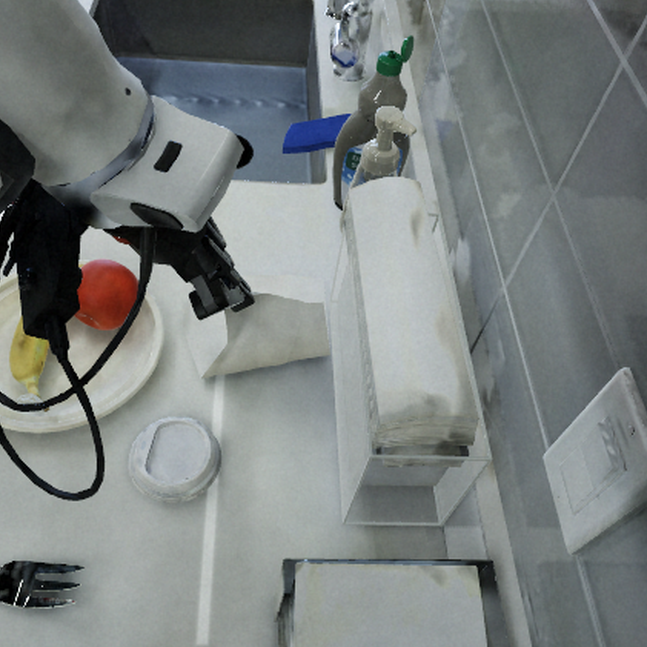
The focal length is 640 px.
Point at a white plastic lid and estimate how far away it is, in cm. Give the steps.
Pixel: (165, 460)
Edges: (129, 460), (221, 460)
Size in pixels = 221 - 129 = 92 px
Physical size ≈ 9.0 cm
Distance = focal length * physical size / size in pixels = 640 * 9.0 / 92 = 62.6 cm
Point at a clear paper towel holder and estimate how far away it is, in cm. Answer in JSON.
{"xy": [418, 484], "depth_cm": 53.6}
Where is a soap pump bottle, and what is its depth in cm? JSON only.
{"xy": [386, 120], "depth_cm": 69.8}
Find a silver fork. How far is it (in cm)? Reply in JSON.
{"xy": [9, 587], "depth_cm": 55.4}
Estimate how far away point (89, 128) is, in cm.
35.0
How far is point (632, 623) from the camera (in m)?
0.35
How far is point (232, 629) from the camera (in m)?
0.55
